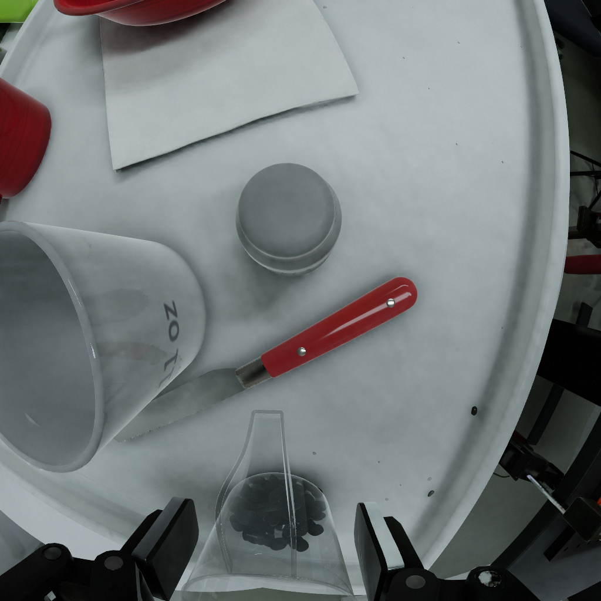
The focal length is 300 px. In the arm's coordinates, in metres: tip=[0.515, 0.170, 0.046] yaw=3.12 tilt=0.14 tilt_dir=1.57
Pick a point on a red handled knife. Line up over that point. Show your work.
Red handled knife: at (374, 311)
Where the gripper would land: (278, 478)
Offset right in the picture ≈ 0.046 m
Offset up in the picture ≈ 0.069 m
Picture right, in the arm's axes = (cos(yaw), sin(yaw)) = (cos(3.12), sin(3.12)) = (-1.000, 0.022)
Picture up, in the arm's axes = (-sin(yaw), cos(yaw)) = (-0.022, -1.000)
Move = offset right * picture right + offset up * picture up = 0.046 * (-1.000, 0.022) + 0.069 * (-0.022, -1.000) = (-0.048, -0.068) m
New position = tip + move = (0.515, 0.170) + (-0.048, -0.068) = (0.467, 0.102) m
Distance to move = sqrt((-0.048)^2 + (-0.068)^2) = 0.083 m
Lined up to begin with (within 0.02 m)? 0.083 >= 0.02, so no
